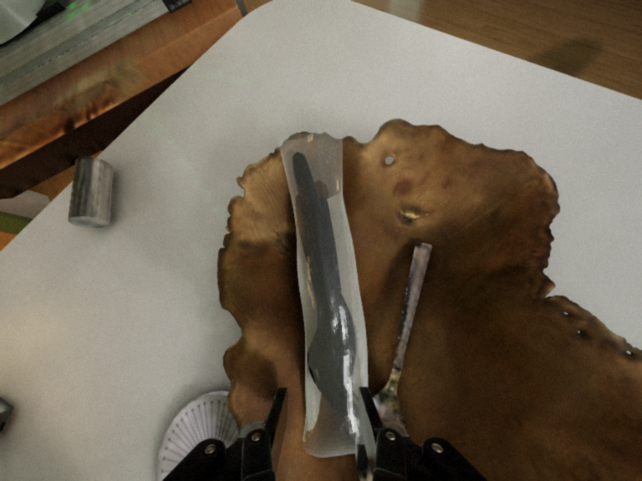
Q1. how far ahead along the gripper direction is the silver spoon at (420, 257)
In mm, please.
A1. 12 mm

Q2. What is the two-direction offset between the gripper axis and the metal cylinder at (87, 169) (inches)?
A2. 10.9 in left and 7.9 in up

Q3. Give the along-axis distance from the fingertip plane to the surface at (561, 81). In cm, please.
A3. 3.1 cm

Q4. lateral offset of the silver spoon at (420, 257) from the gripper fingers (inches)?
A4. 3.0 in right

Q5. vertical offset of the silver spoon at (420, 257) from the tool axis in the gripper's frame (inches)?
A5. 3.8 in up

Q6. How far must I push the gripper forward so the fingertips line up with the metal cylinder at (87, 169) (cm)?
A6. 8.6 cm

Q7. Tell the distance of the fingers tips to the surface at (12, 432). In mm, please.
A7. 333 mm

